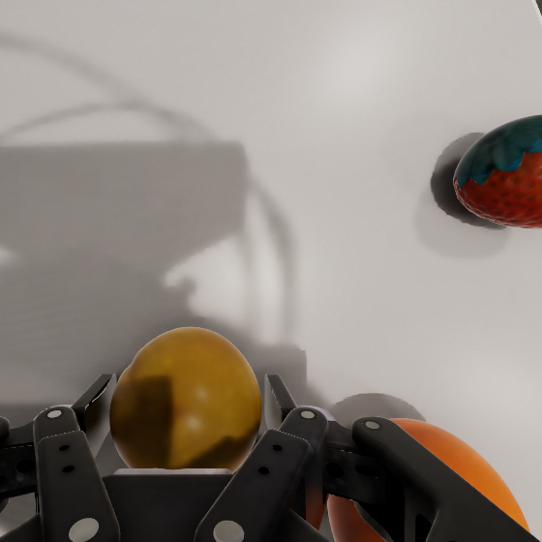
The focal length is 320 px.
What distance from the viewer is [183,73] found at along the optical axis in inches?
5.83

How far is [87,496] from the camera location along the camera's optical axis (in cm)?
5.9

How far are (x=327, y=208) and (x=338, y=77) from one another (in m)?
0.066

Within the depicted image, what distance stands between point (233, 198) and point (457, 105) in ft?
0.401

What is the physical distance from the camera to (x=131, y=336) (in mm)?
152

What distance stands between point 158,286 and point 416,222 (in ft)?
0.442

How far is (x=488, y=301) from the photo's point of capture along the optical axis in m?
0.191

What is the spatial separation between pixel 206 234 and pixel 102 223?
0.053 m

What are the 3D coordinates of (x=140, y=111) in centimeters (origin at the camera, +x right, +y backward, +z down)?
(-6.8, -14.5, -8.1)

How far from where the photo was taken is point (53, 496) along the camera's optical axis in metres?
0.058

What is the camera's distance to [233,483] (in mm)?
69

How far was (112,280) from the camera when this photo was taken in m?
0.148

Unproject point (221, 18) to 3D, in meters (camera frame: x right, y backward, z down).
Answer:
(-0.029, -0.150, -0.127)

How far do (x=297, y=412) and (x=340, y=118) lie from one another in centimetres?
13.8

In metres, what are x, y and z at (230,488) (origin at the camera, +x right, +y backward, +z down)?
(-0.011, -0.068, 0.044)

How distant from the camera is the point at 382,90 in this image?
17.1 centimetres

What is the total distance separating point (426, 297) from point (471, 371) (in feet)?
0.146

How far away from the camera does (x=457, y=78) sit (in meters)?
0.179
